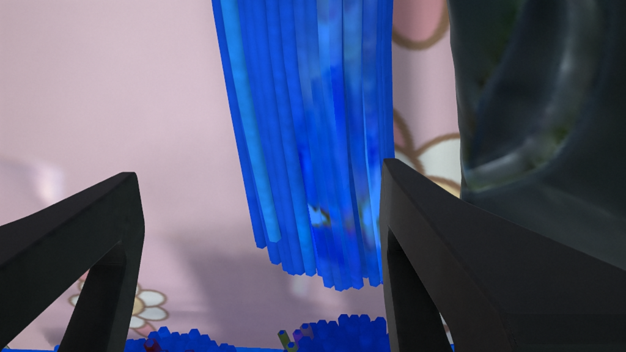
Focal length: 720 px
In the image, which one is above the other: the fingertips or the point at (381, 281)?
the fingertips
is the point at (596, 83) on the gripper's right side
yes
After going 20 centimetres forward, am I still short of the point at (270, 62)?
no
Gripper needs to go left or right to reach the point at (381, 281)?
right
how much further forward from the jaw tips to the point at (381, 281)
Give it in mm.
115 millimetres
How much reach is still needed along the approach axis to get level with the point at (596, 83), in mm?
69 millimetres
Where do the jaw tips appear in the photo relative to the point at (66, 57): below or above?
below
